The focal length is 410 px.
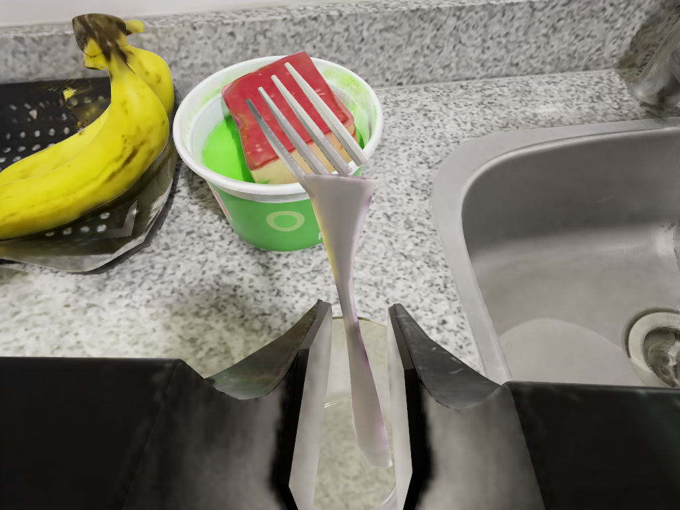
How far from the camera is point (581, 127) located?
418 mm

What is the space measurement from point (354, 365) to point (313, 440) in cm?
5.4

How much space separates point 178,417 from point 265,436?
0.035 m

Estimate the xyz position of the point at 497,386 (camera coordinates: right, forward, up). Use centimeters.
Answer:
(2.8, 7.5, -2.4)

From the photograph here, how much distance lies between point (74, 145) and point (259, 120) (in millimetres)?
314

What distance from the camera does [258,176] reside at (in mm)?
266

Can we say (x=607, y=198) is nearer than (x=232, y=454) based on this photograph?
No

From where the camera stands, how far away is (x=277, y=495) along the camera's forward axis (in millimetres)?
79

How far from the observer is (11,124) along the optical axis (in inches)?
15.95

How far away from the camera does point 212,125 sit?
324 millimetres

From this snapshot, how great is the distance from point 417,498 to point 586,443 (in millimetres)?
74

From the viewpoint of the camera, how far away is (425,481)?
79 mm

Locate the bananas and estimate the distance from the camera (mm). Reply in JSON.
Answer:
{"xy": [69, 195], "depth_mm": 316}

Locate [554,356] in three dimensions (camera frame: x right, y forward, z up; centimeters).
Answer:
(23.2, 44.7, -11.1)

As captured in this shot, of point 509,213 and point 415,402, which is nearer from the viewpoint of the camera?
point 415,402

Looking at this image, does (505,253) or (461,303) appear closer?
(461,303)

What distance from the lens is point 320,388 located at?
12.1 cm

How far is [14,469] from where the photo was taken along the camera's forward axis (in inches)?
1.15
